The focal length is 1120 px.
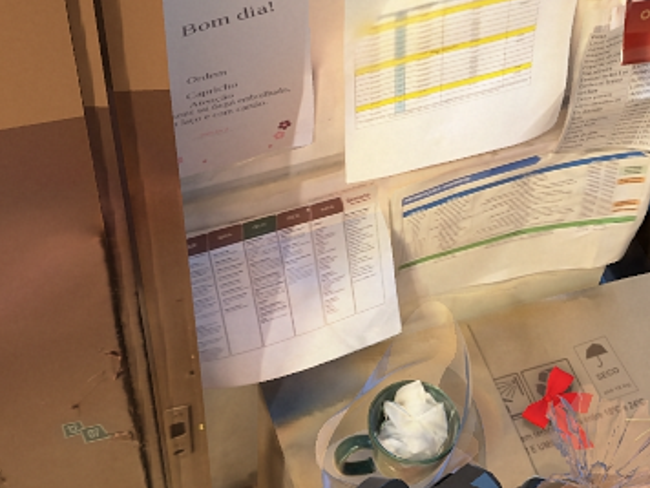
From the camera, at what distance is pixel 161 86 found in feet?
2.22

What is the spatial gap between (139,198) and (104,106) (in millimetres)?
101

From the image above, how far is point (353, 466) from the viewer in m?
1.18

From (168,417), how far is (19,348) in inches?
7.93

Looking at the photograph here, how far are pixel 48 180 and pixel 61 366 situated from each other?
0.698ft

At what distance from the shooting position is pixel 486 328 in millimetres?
1325

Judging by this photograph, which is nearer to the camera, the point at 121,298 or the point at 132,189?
the point at 132,189

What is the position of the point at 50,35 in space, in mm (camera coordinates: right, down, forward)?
(-149, -113, 611)

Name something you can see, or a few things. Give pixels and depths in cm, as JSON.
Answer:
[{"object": "dark green mug", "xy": [347, 468], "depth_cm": 116.7}, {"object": "clear cellophane wrapped gift", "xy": [629, 461], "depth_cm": 87.9}]

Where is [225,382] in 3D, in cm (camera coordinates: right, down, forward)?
(-10.1, 14.1, 113.8)

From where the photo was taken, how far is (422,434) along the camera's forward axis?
1.14 meters

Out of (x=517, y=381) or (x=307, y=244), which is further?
(x=517, y=381)

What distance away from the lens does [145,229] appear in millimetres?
781

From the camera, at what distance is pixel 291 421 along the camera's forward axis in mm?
1242

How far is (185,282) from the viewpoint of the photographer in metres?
0.83

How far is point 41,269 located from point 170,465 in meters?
0.36

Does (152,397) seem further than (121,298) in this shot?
Yes

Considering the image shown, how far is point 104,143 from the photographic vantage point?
69.2 centimetres
